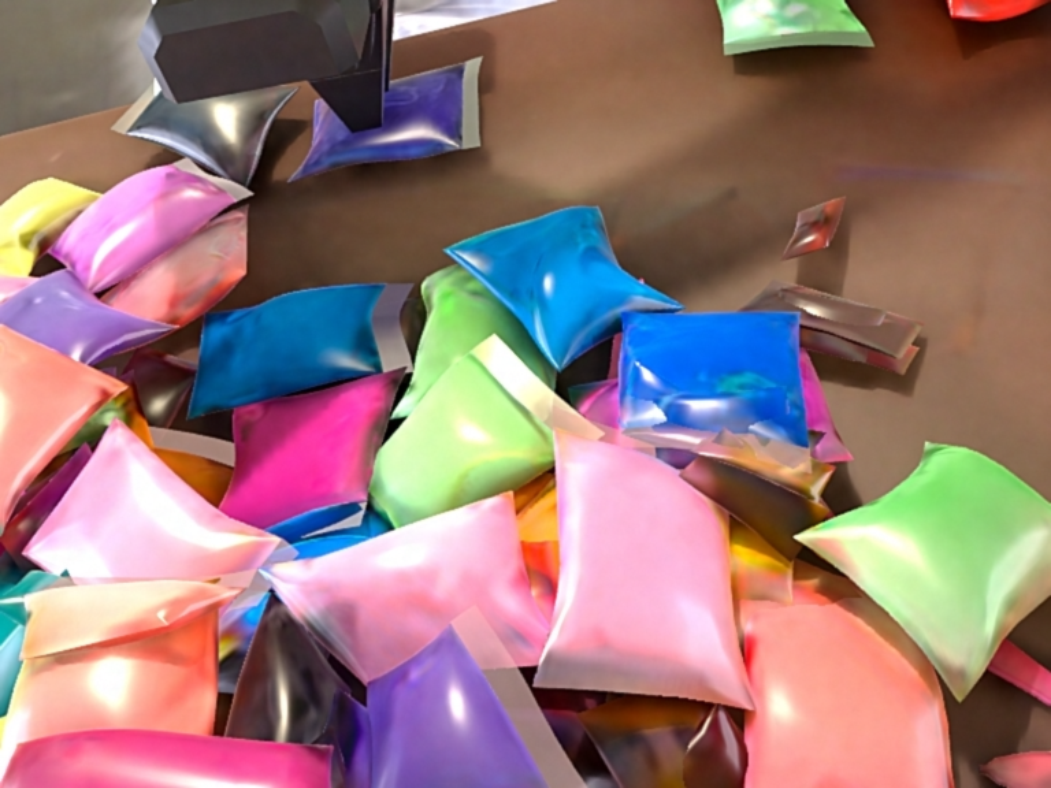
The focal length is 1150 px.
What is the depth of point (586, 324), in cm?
34.4
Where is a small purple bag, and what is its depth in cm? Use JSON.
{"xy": [439, 111], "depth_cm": 43.8}
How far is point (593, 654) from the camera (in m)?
0.254
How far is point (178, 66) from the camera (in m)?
0.330
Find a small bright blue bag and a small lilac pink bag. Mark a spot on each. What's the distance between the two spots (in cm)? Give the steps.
Small bright blue bag: pixel (552, 277), depth ≈ 34.9 cm
Small lilac pink bag: pixel (171, 194), depth ≈ 43.3 cm
Difference across the image ≈ 14.7 cm
Depth difference = 43.3 − 34.9 = 8.4 cm
Distance = √(difference across the image² + depth difference²) = √(14.7² + 8.4²) = 16.9 cm
